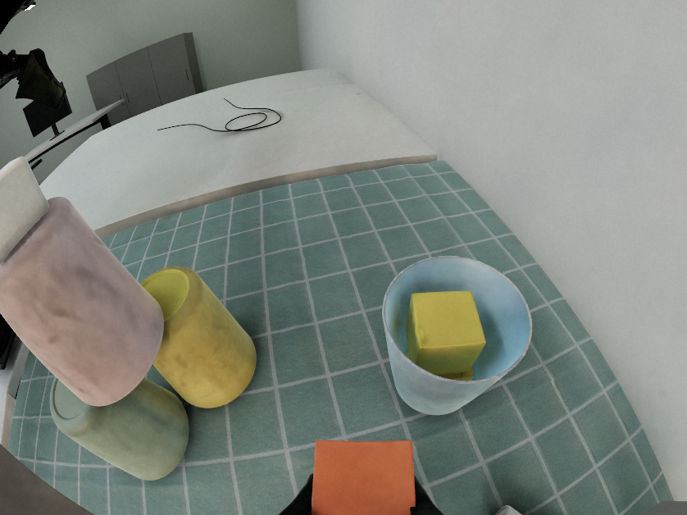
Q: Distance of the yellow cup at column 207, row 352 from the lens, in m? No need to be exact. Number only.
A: 0.16
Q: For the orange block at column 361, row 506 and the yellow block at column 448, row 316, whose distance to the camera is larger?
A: yellow block
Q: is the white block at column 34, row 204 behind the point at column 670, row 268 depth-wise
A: no
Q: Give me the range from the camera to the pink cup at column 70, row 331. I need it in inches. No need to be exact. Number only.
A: 3
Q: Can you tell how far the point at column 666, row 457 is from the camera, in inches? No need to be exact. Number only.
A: 4
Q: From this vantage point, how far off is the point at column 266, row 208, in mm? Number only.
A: 360
